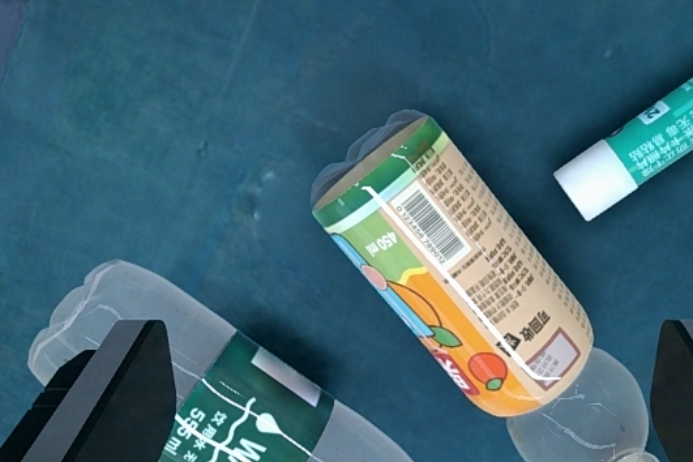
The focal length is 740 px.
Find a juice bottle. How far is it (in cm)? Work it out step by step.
Pixel: (390, 231)
Endpoints: (442, 365), (554, 271)
Apparent size = √((554 − 442)² + (365 − 271)²) = 146 px
Real size ≈ 5.9 cm
Distance = focal length × real size / apparent size = 740 × 5.9 / 146 = 29.9 cm
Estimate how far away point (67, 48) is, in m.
0.324
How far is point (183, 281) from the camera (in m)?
0.349
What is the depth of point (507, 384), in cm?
28.8
